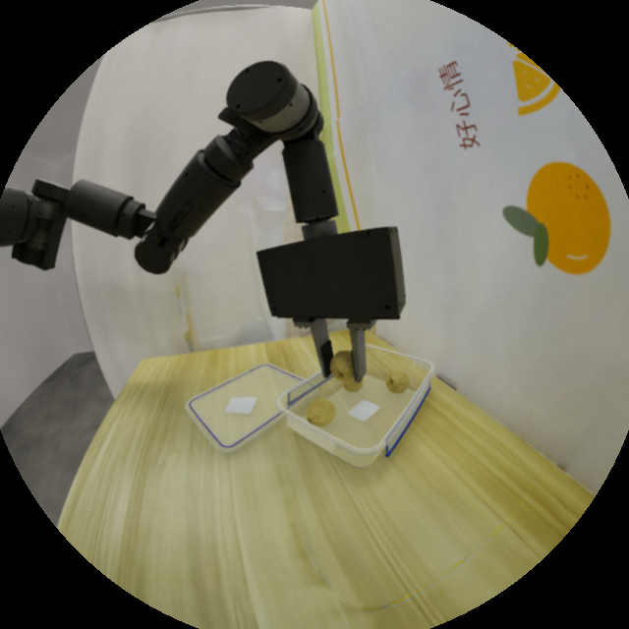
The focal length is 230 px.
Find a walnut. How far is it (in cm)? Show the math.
Pixel: (399, 378)
Opposite edges: (393, 393), (401, 370)
Apparent span = √((401 − 393)² + (393 − 370)²) = 24 px
Actual span ≈ 3.7 cm
Depth = focal length × actual span / apparent span = 230 × 3.7 / 24 = 35.5 cm
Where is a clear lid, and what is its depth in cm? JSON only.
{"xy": [251, 410], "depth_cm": 31.3}
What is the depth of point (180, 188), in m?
0.19
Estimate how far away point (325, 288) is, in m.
0.23
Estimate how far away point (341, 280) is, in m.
0.22
